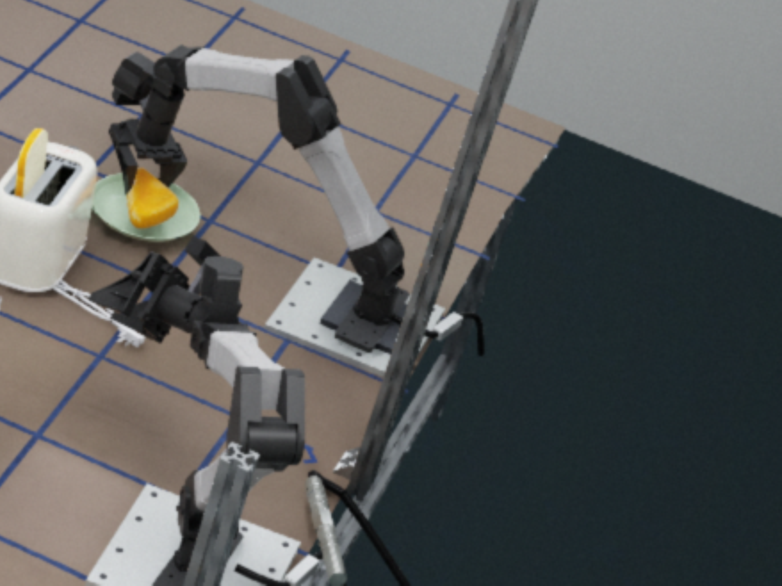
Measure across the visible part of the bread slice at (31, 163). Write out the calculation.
Actual size: about 10.7 cm
Edge pixels: (27, 193), (36, 128)
Size in the image = sqrt((36 - 27)^2 + (193 - 128)^2) = 66 px
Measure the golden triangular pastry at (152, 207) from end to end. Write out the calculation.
Actual size: about 8.3 cm
Edge pixels: (131, 188), (166, 220)
Size in the image = sqrt((166 - 131)^2 + (220 - 188)^2) = 47 px
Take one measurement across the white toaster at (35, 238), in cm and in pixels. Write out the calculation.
Actual size: about 26.4 cm
Edge pixels: (26, 292), (52, 142)
Size in the image = sqrt((52 - 26)^2 + (292 - 142)^2) = 152 px
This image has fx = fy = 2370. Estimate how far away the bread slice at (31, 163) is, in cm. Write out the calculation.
Distance = focal length * actual size / size in the image = 2370 * 10.7 / 66 = 384.2 cm
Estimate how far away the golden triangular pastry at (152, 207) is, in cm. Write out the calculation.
Distance = focal length * actual size / size in the image = 2370 * 8.3 / 47 = 418.5 cm
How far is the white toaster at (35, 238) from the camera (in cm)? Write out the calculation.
Distance = focal length * actual size / size in the image = 2370 * 26.4 / 152 = 411.6 cm
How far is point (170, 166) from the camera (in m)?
4.12
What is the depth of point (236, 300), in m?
3.36
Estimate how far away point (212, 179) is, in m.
4.29
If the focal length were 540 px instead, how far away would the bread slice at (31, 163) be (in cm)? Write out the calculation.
Distance = focal length * actual size / size in the image = 540 * 10.7 / 66 = 87.5 cm
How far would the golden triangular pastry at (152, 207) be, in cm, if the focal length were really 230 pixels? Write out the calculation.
Distance = focal length * actual size / size in the image = 230 * 8.3 / 47 = 40.6 cm
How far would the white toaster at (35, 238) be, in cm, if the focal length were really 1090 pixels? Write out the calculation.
Distance = focal length * actual size / size in the image = 1090 * 26.4 / 152 = 189.3 cm
